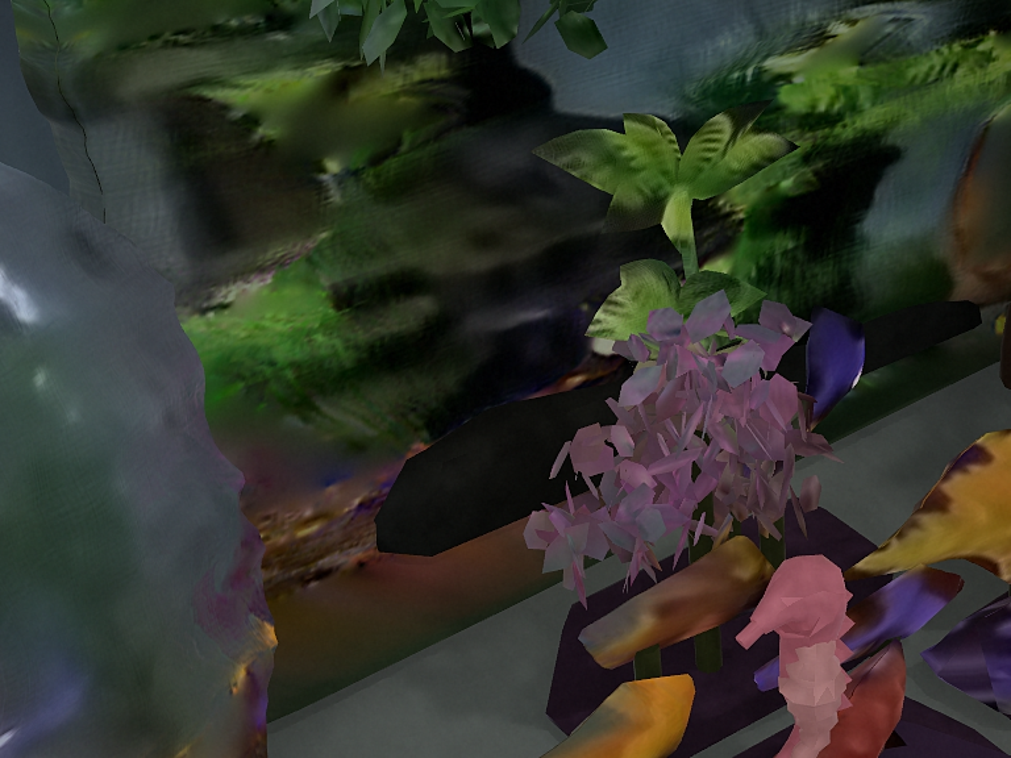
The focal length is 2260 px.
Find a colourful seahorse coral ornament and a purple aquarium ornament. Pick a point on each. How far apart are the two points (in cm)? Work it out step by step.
Colourful seahorse coral ornament: at (899, 721), depth ≈ 45.1 cm
Purple aquarium ornament: at (718, 438), depth ≈ 42.4 cm
Offset across the image ≈ 6.9 cm
Depth offset = 45.1 - 42.4 = 2.7 cm
Total distance = √(offset across the image² + depth offset²) = √(6.9² + 2.7²) = 7.4 cm
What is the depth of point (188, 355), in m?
0.444
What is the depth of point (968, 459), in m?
0.458
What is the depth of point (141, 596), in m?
0.423
